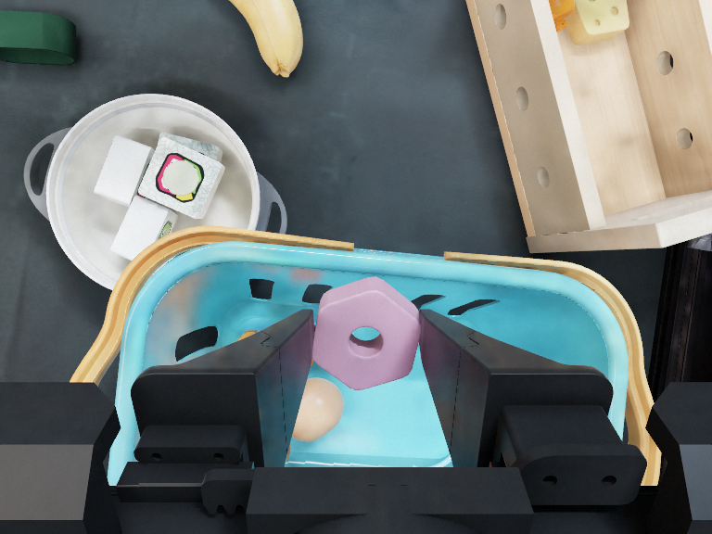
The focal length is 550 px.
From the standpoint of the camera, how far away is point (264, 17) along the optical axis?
1.129 feet

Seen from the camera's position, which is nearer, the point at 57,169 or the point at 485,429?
the point at 485,429

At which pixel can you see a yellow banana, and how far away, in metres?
(280,57), 0.351 metres

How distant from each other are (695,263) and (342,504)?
40.2 cm

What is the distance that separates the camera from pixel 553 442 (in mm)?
116

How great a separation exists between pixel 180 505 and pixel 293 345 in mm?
52

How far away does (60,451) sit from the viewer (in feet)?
0.333

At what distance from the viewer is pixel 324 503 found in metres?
0.093

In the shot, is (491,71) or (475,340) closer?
(475,340)

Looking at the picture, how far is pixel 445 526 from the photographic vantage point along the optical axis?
91mm

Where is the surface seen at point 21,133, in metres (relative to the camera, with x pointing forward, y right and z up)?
(0.351, -0.214, 0.086)

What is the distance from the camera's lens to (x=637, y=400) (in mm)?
286

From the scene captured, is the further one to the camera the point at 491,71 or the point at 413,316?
the point at 491,71

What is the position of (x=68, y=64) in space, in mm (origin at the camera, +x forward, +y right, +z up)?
(351, -185, 130)

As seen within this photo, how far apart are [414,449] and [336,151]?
216mm

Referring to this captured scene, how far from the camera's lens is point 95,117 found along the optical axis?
0.307m

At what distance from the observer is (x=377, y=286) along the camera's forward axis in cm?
18.8

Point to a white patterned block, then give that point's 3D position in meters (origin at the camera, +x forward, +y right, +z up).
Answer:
[182,172], at (0.318, -0.101, 0.055)

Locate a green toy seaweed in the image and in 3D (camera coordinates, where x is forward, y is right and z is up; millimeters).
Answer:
(57,45), at (330, -180, 133)

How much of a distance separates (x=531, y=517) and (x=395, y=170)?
0.314 m
